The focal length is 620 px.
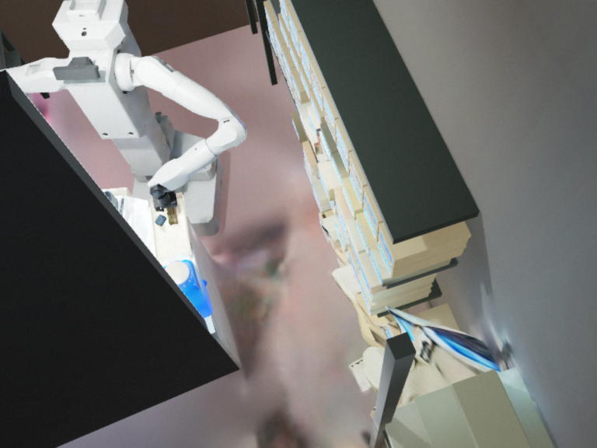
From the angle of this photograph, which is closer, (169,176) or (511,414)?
(511,414)

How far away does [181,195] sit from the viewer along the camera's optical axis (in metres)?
3.037

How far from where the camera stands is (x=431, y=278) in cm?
274.9

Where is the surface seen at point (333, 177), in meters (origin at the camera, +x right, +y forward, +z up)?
(0.157, 2.820, 0.211)

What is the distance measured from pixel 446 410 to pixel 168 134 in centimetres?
211.4

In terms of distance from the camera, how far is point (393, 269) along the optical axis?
7.686 ft

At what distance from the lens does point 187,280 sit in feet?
7.911

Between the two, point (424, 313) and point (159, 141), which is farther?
point (159, 141)

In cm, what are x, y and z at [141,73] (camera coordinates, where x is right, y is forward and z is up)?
(-65.0, 255.9, 62.1)

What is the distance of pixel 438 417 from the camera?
214.9 cm

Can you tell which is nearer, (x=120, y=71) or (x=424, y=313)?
(x=120, y=71)

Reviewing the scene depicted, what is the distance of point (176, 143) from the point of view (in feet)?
11.642

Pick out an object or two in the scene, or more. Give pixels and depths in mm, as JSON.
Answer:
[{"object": "blue container", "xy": [194, 293], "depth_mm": 2482}]

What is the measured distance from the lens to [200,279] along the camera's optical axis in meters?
2.608

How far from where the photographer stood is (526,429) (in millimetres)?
2202

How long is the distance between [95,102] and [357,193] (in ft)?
3.793

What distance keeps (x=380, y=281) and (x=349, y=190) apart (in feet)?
1.338

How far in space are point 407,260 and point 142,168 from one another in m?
1.577
